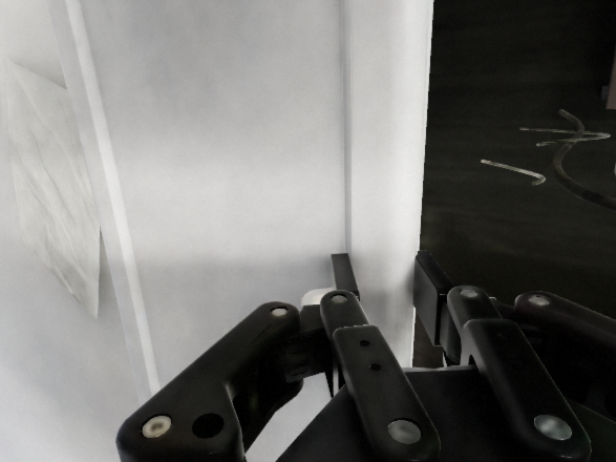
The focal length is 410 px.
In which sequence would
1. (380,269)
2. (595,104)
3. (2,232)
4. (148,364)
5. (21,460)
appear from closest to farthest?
(380,269)
(148,364)
(2,232)
(21,460)
(595,104)

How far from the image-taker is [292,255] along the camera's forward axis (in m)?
0.187

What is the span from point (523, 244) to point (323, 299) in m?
1.189

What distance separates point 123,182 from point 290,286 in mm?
123

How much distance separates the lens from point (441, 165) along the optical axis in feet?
3.977

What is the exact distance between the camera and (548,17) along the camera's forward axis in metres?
0.984

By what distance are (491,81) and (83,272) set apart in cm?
108.6

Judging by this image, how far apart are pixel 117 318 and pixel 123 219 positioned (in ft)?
0.458

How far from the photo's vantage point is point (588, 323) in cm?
10.6

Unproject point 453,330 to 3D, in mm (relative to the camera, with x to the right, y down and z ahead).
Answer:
(45, 31, 126)

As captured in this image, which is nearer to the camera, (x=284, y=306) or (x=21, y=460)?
(x=284, y=306)

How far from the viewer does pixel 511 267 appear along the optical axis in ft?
3.886

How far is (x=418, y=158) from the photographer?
148 millimetres

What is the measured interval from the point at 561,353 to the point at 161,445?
114 mm

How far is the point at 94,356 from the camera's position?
1.294ft

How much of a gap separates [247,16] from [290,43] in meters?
0.023

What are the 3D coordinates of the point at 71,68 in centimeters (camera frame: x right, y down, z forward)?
(-12.9, -8.8, 22.6)

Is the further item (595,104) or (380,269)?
(595,104)

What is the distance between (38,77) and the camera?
0.287 metres

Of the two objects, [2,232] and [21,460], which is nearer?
[2,232]

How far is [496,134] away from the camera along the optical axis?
1112 millimetres

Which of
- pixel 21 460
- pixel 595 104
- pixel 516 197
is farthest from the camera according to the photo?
pixel 516 197

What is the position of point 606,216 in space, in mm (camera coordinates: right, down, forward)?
(749, -35, 1030)
